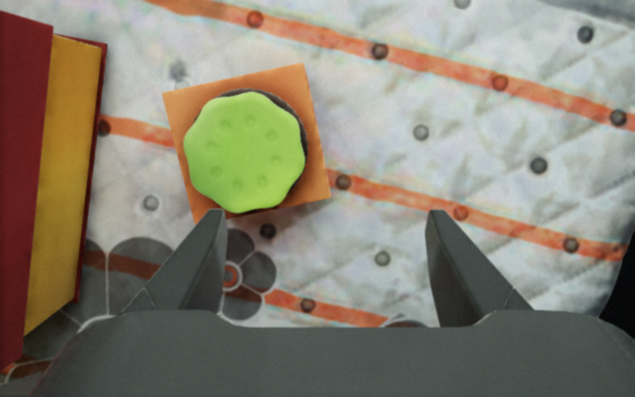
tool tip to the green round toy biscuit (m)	0.063
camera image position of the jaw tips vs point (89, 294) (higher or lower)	higher
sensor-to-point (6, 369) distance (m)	0.292
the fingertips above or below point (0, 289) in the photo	above
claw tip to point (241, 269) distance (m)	0.143
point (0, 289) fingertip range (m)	0.137
